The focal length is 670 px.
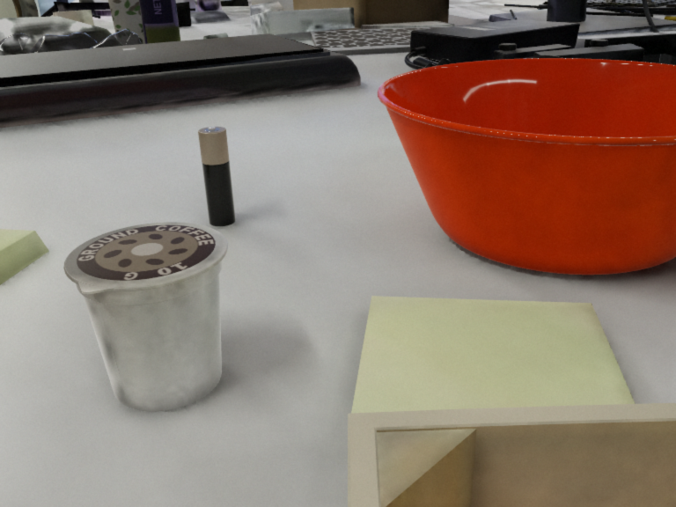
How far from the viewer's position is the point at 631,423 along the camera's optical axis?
0.322 ft

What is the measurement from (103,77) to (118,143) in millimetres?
134

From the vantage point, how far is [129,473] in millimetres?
181

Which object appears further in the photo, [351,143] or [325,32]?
[325,32]

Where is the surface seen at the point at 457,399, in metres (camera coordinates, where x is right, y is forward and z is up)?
(0.033, 0.187, -0.041)

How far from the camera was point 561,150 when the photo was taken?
0.23 m

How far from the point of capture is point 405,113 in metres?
0.27

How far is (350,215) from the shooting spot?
35.2cm

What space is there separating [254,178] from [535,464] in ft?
1.10

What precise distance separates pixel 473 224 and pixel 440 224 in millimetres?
32

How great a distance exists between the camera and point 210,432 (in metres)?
0.20

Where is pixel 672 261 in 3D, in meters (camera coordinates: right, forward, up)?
(0.144, 0.287, -0.004)

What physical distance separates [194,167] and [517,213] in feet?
0.82

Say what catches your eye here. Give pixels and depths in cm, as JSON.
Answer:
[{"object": "small white container", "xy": [130, 305], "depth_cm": 18.5}, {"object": "orange bowl", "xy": [493, 156], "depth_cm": 24.5}, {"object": "small cylinder", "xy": [212, 168], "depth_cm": 32.9}, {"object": "long black slab", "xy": [170, 69], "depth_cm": 63.0}]

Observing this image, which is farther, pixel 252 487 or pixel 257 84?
pixel 257 84

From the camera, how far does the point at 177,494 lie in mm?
173

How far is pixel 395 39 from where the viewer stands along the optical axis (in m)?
0.97

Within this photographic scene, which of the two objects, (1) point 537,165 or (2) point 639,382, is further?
(1) point 537,165
